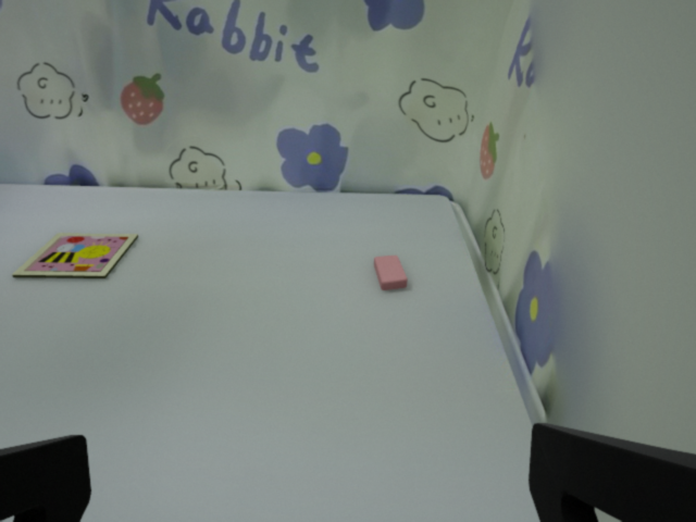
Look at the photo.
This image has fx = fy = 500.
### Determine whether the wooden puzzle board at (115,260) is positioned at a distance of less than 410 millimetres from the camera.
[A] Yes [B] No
B

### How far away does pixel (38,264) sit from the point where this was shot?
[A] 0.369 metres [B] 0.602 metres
B

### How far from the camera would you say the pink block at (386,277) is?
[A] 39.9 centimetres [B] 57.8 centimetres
B

